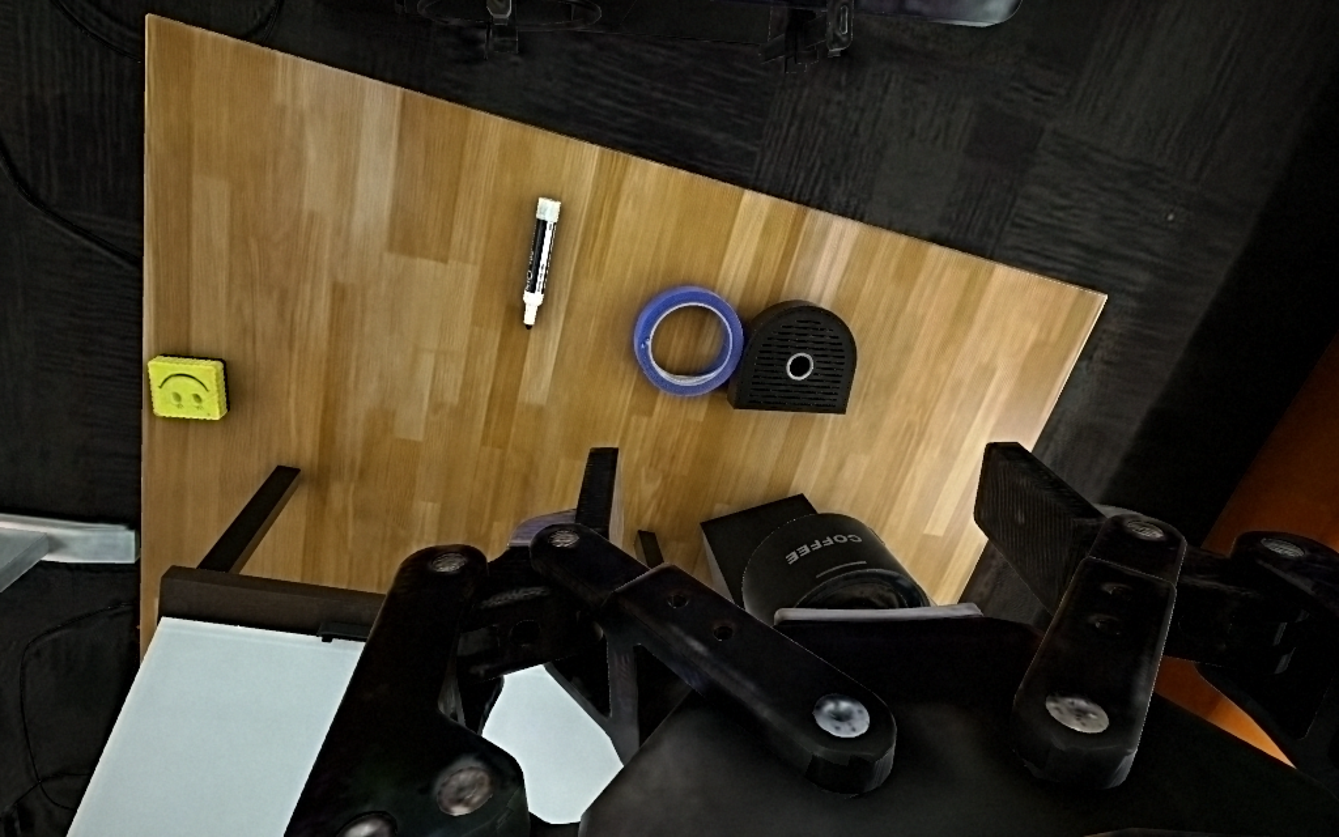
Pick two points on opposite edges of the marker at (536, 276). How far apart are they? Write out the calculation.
Physical span ~ 11.6 cm
Endpoints: (528, 329), (550, 199)
Span in pixels = sqrt((550 - 528)**2 + (329 - 199)**2) = 132 px
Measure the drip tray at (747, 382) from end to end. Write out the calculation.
Physical span ~ 10.0 cm
Endpoints: (794, 407), (799, 310)
Span in pixels = sqrt((799 - 794)**2 + (407 - 310)**2) = 97 px
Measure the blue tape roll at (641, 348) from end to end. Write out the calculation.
Physical span ~ 10.5 cm
Endpoints: (649, 302), (726, 379)
Span in pixels = sqrt((726 - 649)**2 + (379 - 302)**2) = 109 px
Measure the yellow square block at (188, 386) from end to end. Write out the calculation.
Physical span ~ 5.4 cm
Endpoints: (186, 418), (190, 355)
Span in pixels = sqrt((190 - 186)**2 + (418 - 355)**2) = 63 px
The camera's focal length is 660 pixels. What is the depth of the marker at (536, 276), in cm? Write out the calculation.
Depth = focal length * physical span / span in pixels = 660 * 11.6 / 132 = 58.0 cm
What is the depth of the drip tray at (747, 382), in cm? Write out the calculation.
Depth = focal length * physical span / span in pixels = 660 * 10.0 / 97 = 68.0 cm
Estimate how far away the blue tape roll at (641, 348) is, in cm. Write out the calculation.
Depth = focal length * physical span / span in pixels = 660 * 10.5 / 109 = 63.6 cm
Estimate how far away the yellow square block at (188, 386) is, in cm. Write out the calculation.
Depth = focal length * physical span / span in pixels = 660 * 5.4 / 63 = 56.6 cm
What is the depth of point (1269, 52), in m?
1.43
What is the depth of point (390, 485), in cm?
65.0
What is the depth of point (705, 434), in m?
0.69
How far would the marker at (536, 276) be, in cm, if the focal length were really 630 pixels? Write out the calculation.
Depth = focal length * physical span / span in pixels = 630 * 11.6 / 132 = 55.4 cm
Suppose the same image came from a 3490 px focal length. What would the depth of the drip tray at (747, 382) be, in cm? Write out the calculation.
Depth = focal length * physical span / span in pixels = 3490 * 10.0 / 97 = 359.8 cm
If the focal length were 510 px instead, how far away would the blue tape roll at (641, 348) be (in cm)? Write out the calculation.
Depth = focal length * physical span / span in pixels = 510 * 10.5 / 109 = 49.1 cm
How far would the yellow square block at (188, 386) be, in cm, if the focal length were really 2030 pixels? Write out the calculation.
Depth = focal length * physical span / span in pixels = 2030 * 5.4 / 63 = 174.0 cm
